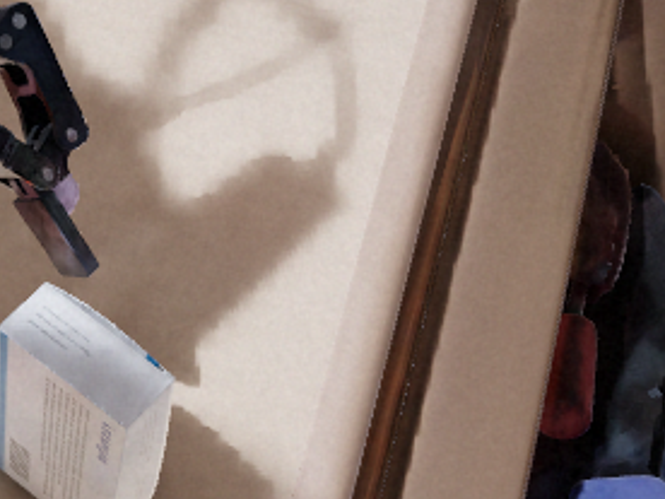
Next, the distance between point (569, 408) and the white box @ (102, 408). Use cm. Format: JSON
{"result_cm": 42.9}
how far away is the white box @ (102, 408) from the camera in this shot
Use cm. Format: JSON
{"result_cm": 63.8}
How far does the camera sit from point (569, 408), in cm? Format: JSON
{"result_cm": 100.2}
